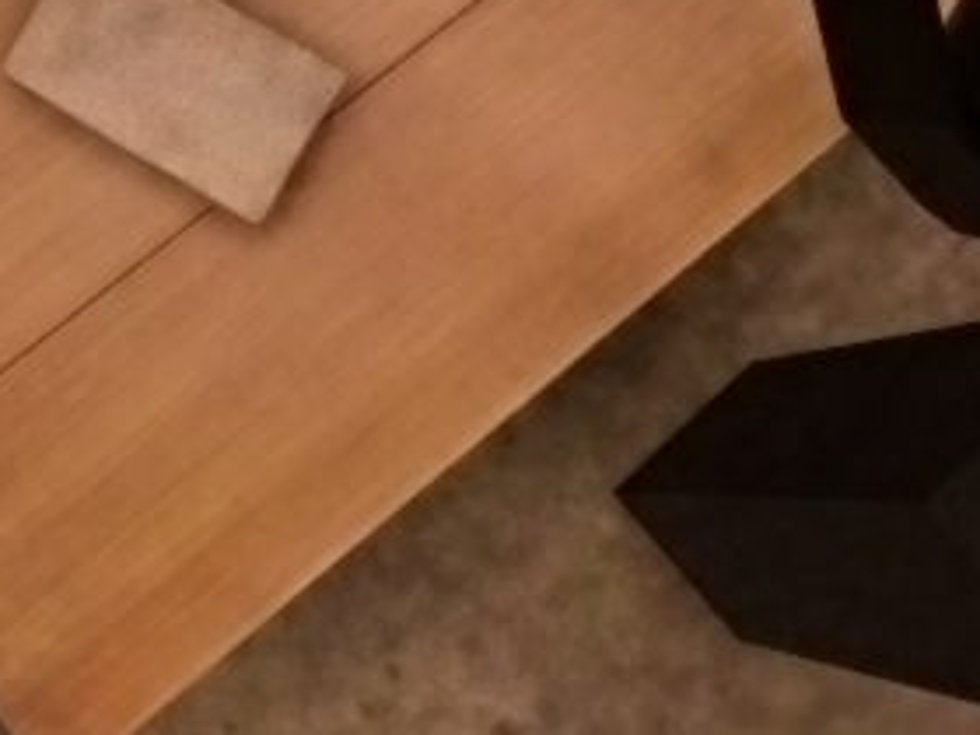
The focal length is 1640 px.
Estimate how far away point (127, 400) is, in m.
0.640
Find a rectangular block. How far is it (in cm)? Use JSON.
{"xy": [166, 71], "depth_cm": 63.2}
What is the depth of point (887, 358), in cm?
92.9
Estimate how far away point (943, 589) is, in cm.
76.0
